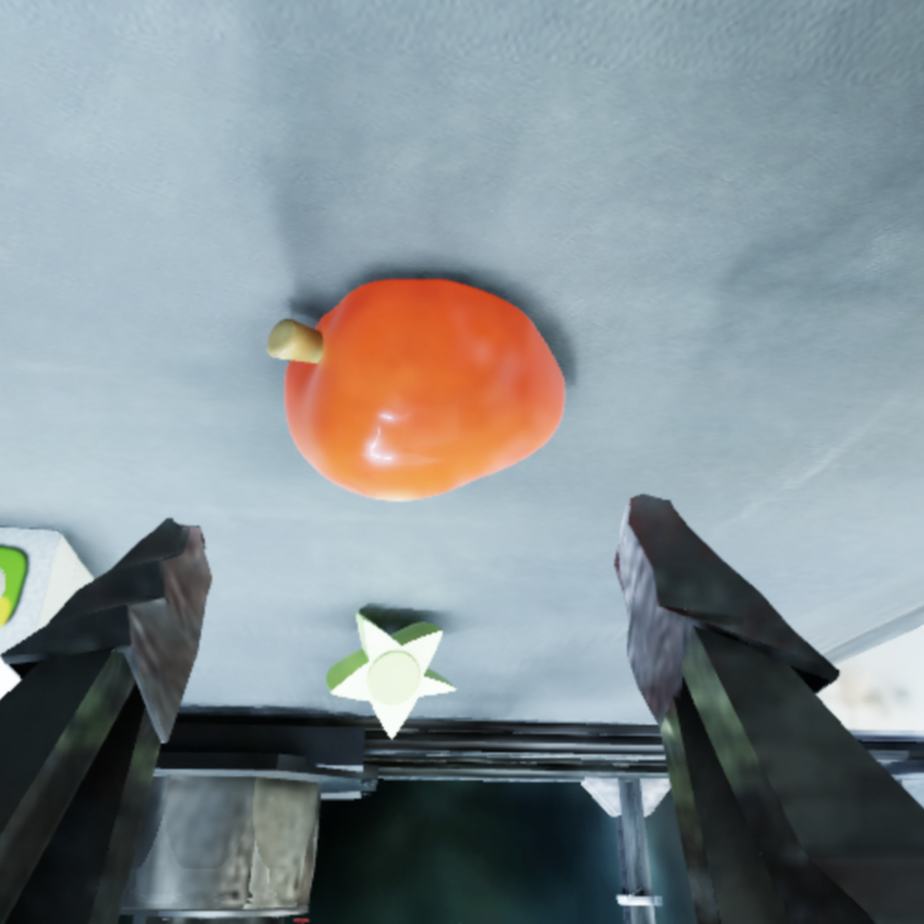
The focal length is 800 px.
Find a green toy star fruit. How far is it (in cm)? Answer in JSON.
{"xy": [386, 672], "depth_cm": 29.7}
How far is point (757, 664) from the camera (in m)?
0.095
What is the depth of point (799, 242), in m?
0.127
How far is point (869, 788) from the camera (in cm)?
8.0
